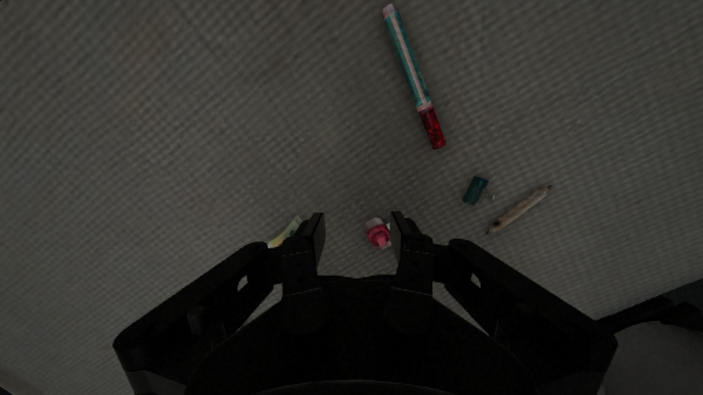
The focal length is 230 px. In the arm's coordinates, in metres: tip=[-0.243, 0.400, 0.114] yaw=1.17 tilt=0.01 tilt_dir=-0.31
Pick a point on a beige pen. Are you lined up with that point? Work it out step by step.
Beige pen: pixel (538, 192)
Going straight down, the gripper lands at: (356, 181)
Gap right in the image: about 0.218 m
Gap up in the image: about -0.018 m
Image right, in the arm's axes = (cos(yaw), sin(yaw)) = (cos(1.17), sin(1.17)) = (0.390, 0.921)
Image up, in the arm's axes = (-sin(yaw), cos(yaw)) = (-0.921, 0.390)
Move = gap right * image right + gap up * image up = 0.218 * (0.390, 0.921) + (-0.018) * (-0.921, 0.390) = (0.102, 0.194) m
Goal = tip + move = (-0.243, 0.400) + (0.102, 0.194) = (-0.141, 0.594) m
Distance to move = sqrt(0.102^2 + 0.194^2) = 0.219 m
Lined up (within 0.02 m)? 0.219 >= 0.02, so no
